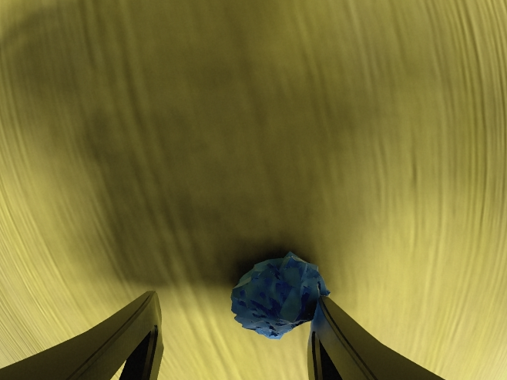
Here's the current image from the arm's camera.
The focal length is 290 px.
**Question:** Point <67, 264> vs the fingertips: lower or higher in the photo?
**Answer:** higher

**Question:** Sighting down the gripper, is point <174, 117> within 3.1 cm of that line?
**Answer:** no

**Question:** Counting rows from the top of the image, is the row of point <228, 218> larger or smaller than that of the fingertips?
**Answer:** smaller

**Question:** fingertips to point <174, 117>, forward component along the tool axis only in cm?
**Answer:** approx. 1.9 cm

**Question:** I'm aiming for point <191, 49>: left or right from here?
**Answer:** left

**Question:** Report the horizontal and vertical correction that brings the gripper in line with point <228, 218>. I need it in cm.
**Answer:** 0.2 cm left and 2.8 cm up

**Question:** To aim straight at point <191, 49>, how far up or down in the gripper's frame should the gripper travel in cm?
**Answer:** 8.2 cm up

